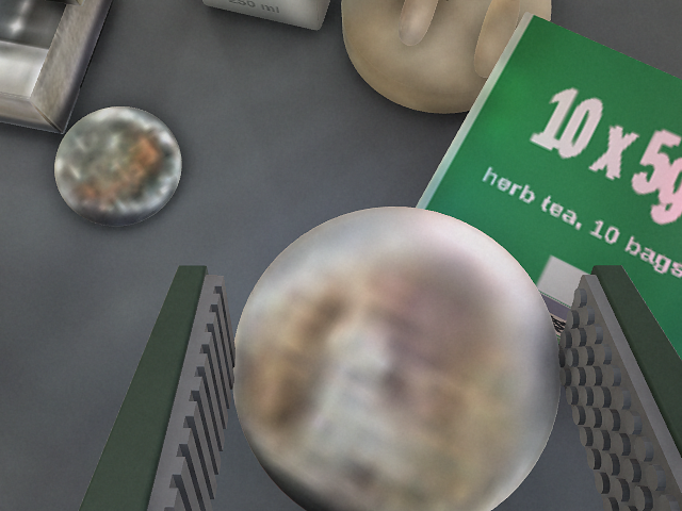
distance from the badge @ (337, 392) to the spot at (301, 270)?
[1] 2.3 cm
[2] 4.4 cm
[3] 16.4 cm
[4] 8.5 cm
1
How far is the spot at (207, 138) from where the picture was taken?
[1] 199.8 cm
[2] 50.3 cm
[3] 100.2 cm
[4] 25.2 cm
4
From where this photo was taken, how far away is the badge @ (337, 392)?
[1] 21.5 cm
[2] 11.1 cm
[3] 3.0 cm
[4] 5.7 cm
2
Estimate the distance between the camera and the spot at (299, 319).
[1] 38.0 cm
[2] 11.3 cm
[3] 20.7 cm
2
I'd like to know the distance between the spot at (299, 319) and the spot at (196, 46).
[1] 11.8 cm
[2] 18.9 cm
2
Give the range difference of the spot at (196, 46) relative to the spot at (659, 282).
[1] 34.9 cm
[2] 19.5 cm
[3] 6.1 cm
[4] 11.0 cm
4
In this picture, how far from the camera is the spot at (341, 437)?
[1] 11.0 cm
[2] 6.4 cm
1
